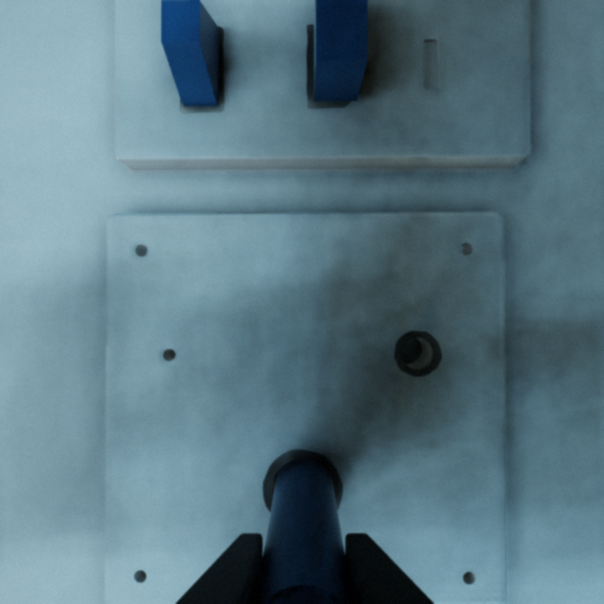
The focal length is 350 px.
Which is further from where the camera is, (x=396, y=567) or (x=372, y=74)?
(x=372, y=74)

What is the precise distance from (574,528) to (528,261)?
8.0cm

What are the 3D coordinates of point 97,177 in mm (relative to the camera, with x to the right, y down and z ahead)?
(-62, -38, 107)

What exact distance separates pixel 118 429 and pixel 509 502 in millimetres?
116

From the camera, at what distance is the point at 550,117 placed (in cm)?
10.6

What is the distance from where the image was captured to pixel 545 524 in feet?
0.34

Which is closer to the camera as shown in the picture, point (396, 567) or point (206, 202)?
point (396, 567)

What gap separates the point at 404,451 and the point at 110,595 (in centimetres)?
9.0

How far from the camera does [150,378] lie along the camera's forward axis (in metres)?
0.10

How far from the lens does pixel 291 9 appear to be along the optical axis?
0.322 ft

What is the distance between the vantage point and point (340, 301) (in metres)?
0.10

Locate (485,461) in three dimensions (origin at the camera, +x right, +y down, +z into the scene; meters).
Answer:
(0.050, 0.044, 0.096)

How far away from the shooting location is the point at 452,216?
0.318 feet

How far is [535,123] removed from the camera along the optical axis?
0.347 feet

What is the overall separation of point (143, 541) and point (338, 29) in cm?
14.0

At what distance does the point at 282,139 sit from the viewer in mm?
98

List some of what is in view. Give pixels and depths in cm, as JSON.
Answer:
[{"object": "blue peg", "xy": [299, 564], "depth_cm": 5.6}]
